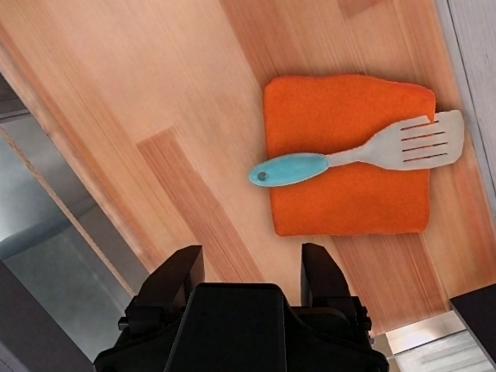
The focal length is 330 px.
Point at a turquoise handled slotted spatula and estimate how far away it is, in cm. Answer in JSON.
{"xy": [278, 172], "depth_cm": 20.6}
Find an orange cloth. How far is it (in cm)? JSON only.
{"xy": [327, 100], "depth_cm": 20.1}
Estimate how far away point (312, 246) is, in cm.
16.5
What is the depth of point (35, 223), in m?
0.626
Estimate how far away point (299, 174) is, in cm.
20.6
